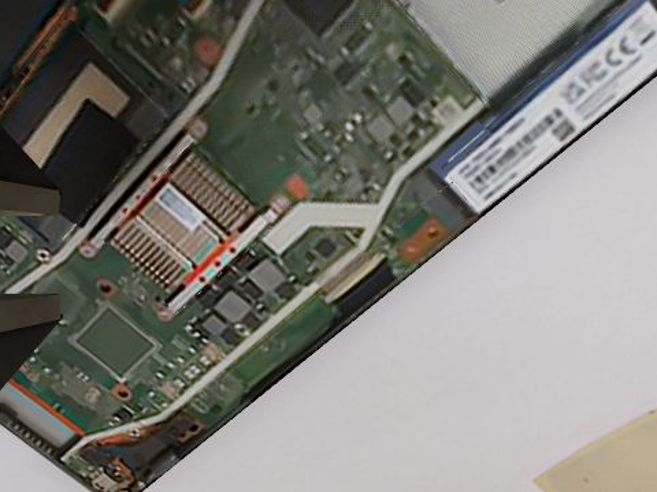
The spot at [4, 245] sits 22.8 cm from the camera.
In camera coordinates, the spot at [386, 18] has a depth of 18.0 cm.
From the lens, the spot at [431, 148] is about 19.5 cm away.
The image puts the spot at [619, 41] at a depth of 17.4 cm.
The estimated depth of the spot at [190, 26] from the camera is 18.8 cm.
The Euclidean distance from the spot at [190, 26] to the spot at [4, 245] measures 10.4 cm.
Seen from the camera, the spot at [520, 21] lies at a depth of 18.0 cm.
